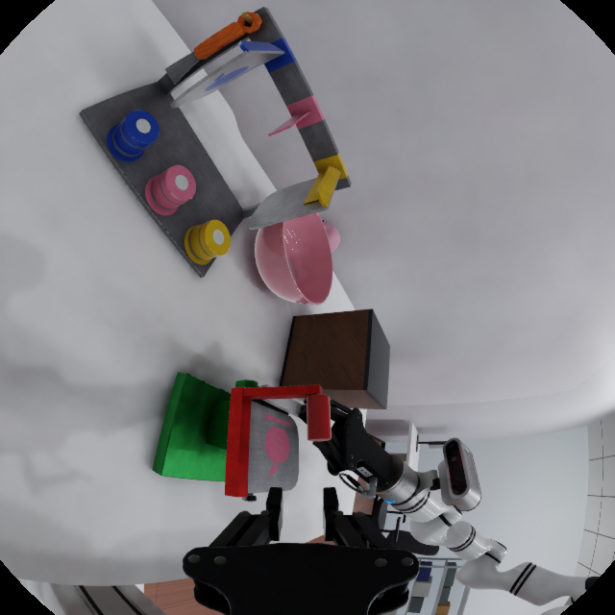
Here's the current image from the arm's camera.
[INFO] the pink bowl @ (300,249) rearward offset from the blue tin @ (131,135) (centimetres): 27.4
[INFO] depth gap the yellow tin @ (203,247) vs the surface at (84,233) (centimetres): 8.9
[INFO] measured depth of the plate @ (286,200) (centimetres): 25.4
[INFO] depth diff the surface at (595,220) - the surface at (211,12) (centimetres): 12.1
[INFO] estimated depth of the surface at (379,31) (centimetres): 20.9
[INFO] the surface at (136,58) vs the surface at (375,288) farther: surface at (375,288)
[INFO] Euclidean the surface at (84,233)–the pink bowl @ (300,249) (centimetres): 32.4
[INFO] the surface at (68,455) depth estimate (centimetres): 12.8
